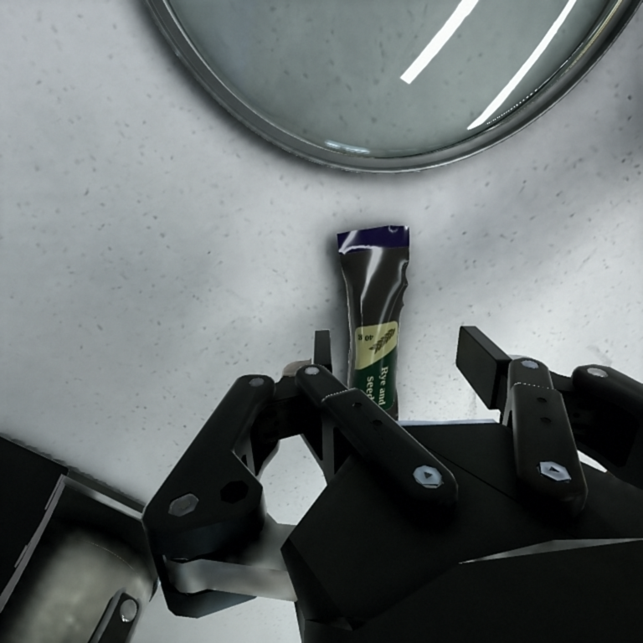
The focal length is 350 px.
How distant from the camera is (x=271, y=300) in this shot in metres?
0.243

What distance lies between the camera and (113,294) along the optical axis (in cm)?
23.9

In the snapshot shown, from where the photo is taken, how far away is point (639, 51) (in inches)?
7.69

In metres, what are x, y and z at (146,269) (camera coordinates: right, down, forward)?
(-0.117, -0.035, 0.233)

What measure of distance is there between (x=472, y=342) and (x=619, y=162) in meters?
0.177

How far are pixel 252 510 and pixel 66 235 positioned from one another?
236 mm

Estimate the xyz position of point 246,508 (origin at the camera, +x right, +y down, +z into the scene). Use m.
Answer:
(-0.015, 0.037, 0.069)

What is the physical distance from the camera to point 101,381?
26.3 cm

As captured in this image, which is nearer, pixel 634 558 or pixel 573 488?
pixel 634 558

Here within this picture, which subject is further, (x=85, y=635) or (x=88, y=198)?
(x=85, y=635)

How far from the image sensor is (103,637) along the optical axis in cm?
20.7

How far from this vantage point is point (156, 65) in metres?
0.193

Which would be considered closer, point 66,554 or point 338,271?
point 338,271

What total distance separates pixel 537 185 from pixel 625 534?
0.708 ft

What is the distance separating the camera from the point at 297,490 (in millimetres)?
305

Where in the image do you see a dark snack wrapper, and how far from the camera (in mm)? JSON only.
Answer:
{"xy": [380, 274], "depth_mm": 224}

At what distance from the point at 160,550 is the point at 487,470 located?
0.232 ft

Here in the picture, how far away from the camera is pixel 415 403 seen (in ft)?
0.906
